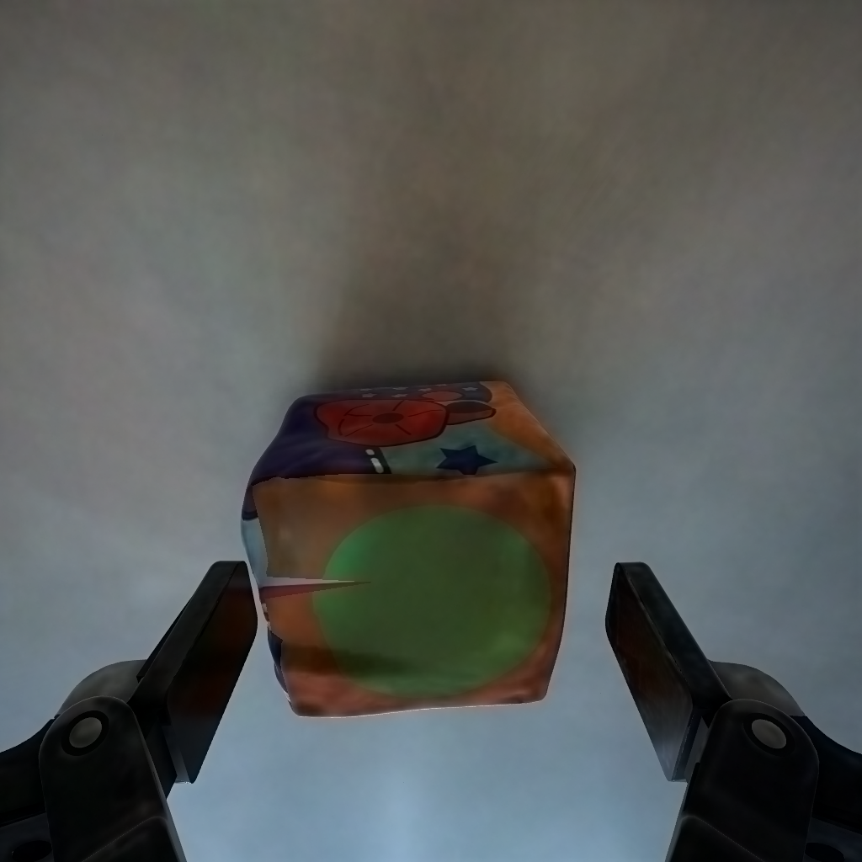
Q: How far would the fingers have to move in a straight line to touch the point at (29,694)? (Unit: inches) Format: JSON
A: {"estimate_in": 9.9}
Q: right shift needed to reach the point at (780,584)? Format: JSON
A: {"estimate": true}
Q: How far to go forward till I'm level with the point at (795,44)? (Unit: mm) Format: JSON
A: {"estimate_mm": 76}
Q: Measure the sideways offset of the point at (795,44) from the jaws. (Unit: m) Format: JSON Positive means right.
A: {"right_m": 0.110}
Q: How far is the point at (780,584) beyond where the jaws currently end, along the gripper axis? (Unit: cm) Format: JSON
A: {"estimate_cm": 7.2}
